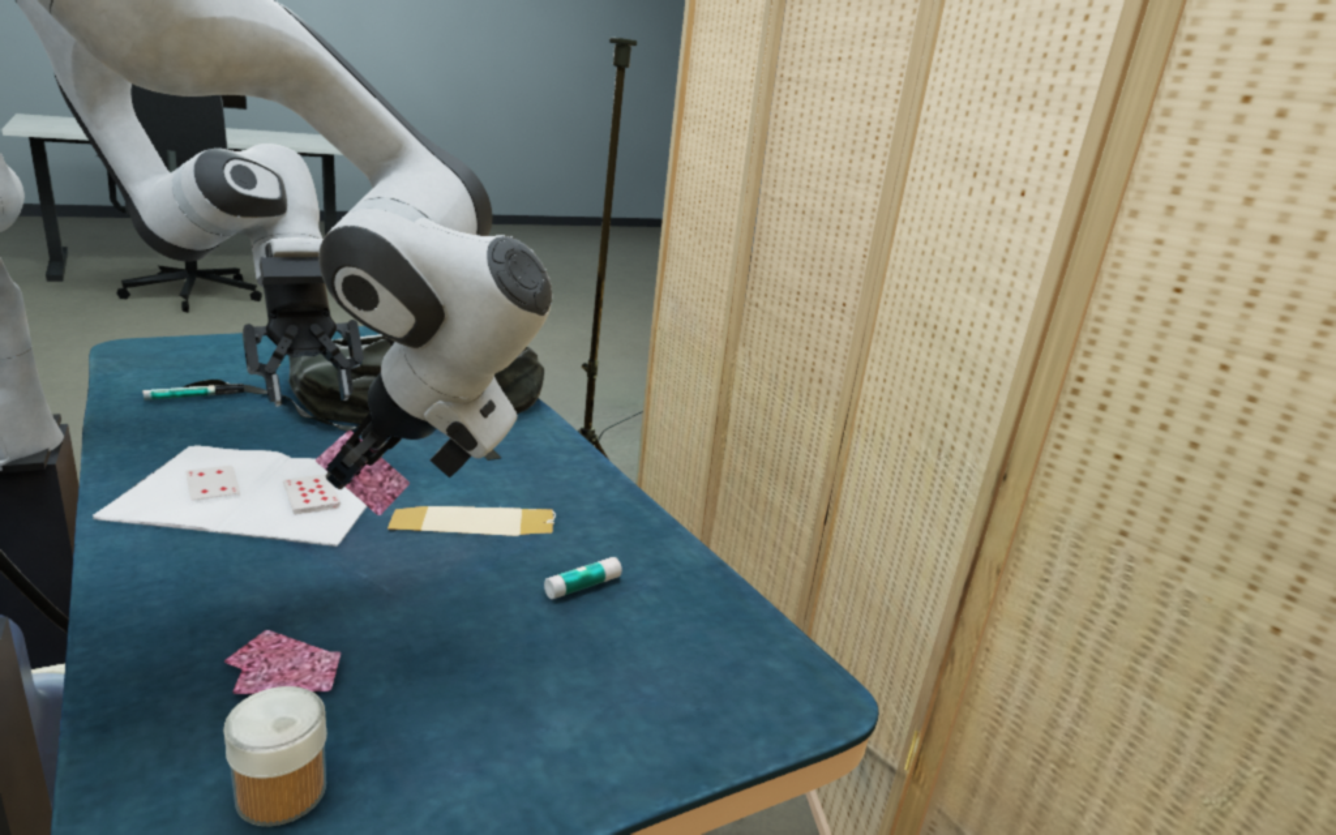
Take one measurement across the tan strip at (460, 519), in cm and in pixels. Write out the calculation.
Physical size: about 21.5 cm
Endpoints: (391, 518), (554, 522)
Size in the image = sqrt((554 - 391)^2 + (522 - 518)^2) = 163 px
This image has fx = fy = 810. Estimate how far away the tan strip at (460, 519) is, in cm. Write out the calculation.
Distance = focal length * physical size / size in the image = 810 * 21.5 / 163 = 106.8 cm
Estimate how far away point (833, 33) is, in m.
1.54
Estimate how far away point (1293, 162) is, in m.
0.78
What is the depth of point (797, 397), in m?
1.72
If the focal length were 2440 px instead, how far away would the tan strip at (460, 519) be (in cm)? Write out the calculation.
Distance = focal length * physical size / size in the image = 2440 * 21.5 / 163 = 321.8 cm
